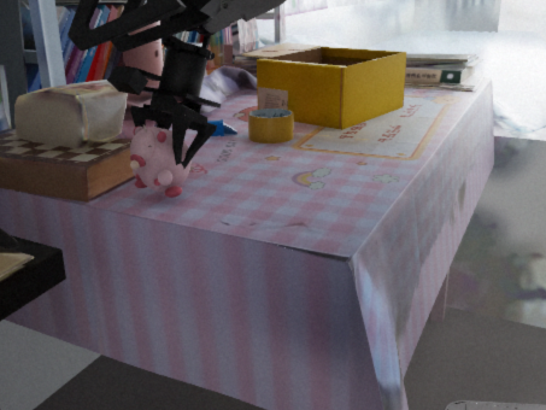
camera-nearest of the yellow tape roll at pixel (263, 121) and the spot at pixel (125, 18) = The spot at pixel (125, 18)
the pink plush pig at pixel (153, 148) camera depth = 75.5 centimetres
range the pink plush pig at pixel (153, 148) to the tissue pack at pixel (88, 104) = 16.2 centimetres
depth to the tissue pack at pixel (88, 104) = 84.3 centimetres
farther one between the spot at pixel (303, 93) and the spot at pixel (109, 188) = The spot at pixel (303, 93)
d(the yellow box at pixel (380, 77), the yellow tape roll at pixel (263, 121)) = 30.6 centimetres
